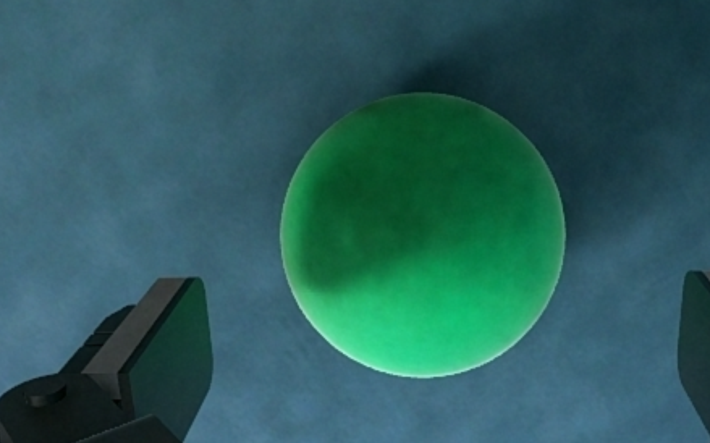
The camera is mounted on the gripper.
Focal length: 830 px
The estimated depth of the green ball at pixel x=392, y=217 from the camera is 0.157m.
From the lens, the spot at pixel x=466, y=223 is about 0.156m away.
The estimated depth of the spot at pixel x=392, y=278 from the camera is 0.158m.
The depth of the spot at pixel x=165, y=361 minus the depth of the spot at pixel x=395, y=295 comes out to -0.030m.
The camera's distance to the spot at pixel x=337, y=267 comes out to 0.163m.
